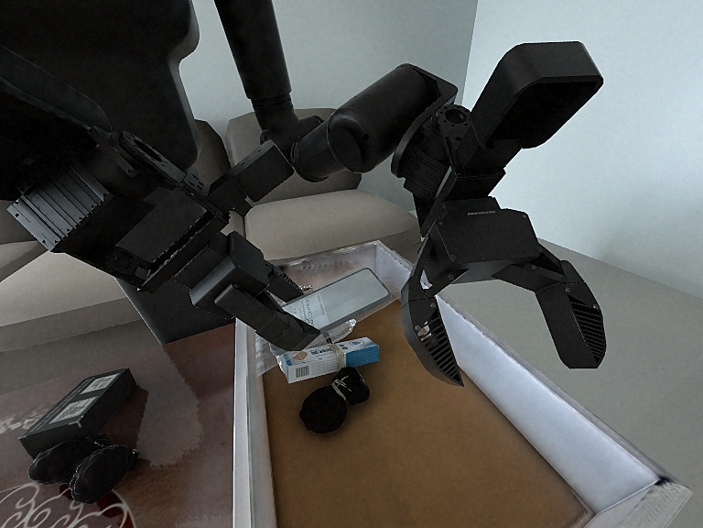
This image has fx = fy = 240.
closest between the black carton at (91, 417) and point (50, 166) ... Point (50, 166).
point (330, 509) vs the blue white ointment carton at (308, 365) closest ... Point (330, 509).
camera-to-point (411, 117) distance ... 27.5 centimetres.
